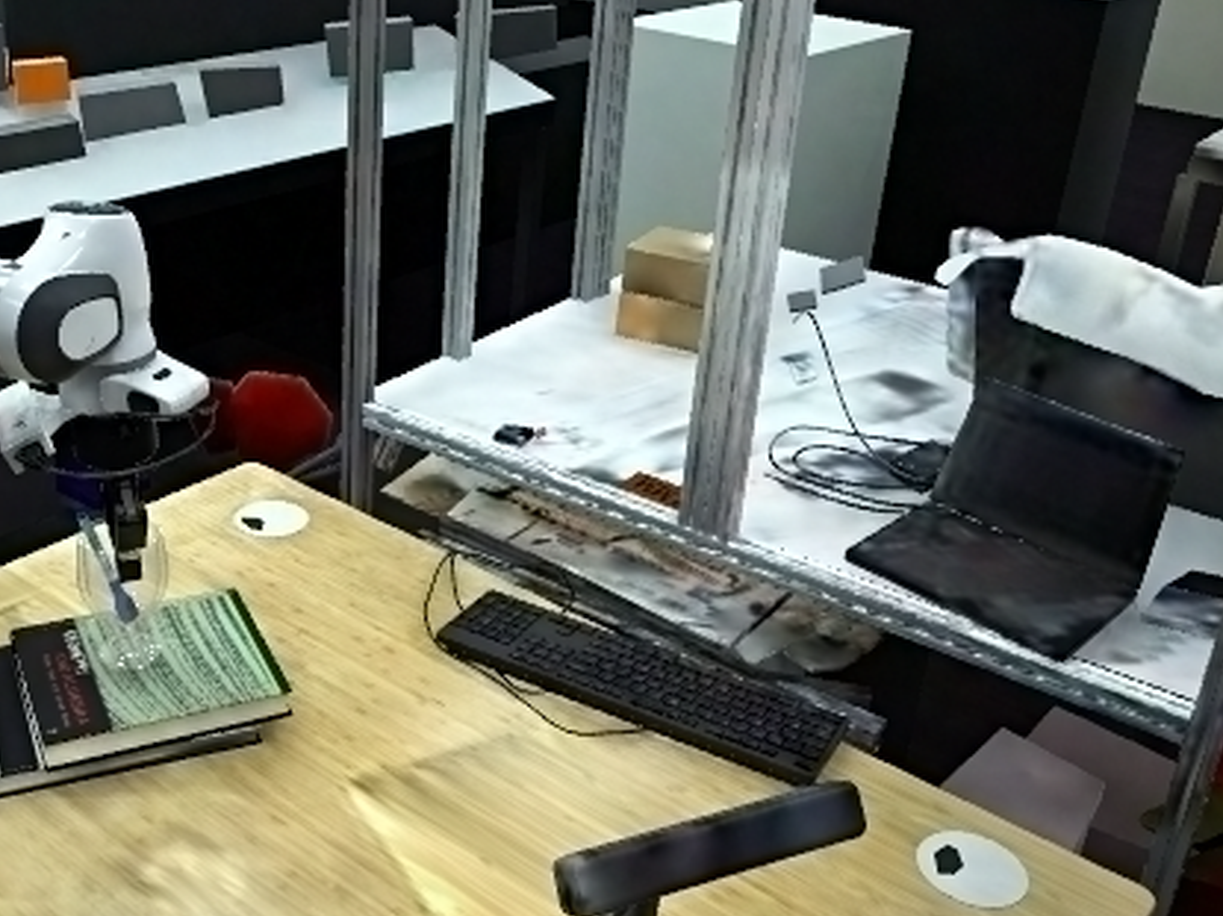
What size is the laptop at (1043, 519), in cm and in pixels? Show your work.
Physical size ≈ 28.6 cm
Opposite edges: (940, 470), (1145, 568)
Size in the image = √((1145 − 940)² + (568 − 470)²) = 227 px
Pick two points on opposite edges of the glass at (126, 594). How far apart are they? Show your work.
Physical size ≈ 7.6 cm
Opposite edges: (83, 594), (165, 594)
Size in the image = 165 − 83 = 82 px
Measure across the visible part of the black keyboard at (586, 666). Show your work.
Physical size ≈ 43.2 cm
Opposite edges: (454, 618), (830, 755)
Size in the image = √((830 − 454)² + (755 − 618)²) = 400 px
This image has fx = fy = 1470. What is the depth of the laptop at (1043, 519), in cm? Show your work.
Depth = focal length × physical size / size in the image = 1470 × 28.6 / 227 = 185.2 cm
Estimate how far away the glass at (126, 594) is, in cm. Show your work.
Depth = focal length × physical size / size in the image = 1470 × 7.6 / 82 = 136.2 cm
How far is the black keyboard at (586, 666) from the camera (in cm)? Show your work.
Depth = focal length × physical size / size in the image = 1470 × 43.2 / 400 = 158.8 cm
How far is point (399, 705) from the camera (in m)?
1.536
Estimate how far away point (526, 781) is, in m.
1.435
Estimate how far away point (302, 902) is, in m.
1.274
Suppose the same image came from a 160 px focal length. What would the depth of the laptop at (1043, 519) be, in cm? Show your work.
Depth = focal length × physical size / size in the image = 160 × 28.6 / 227 = 20.2 cm
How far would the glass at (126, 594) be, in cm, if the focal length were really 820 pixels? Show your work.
Depth = focal length × physical size / size in the image = 820 × 7.6 / 82 = 76.0 cm
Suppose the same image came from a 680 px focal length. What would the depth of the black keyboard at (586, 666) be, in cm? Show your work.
Depth = focal length × physical size / size in the image = 680 × 43.2 / 400 = 73.4 cm
